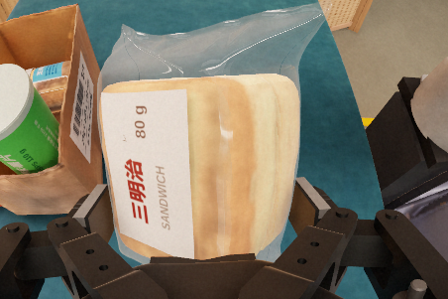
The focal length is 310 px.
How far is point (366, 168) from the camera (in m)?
0.412
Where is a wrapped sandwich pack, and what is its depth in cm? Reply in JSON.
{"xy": [184, 184], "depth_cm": 10.6}
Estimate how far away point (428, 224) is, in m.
0.439
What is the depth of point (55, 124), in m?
0.270
